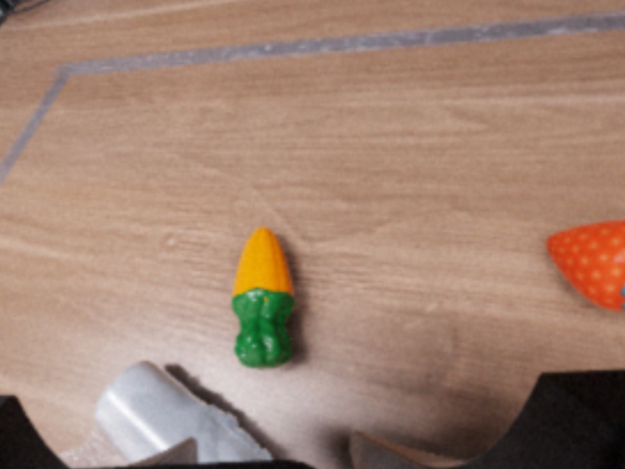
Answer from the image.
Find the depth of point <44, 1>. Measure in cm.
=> 46 cm
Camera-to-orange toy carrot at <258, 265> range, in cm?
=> 21 cm
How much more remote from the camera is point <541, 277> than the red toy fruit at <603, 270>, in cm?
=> 4 cm
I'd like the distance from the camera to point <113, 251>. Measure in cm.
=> 27 cm
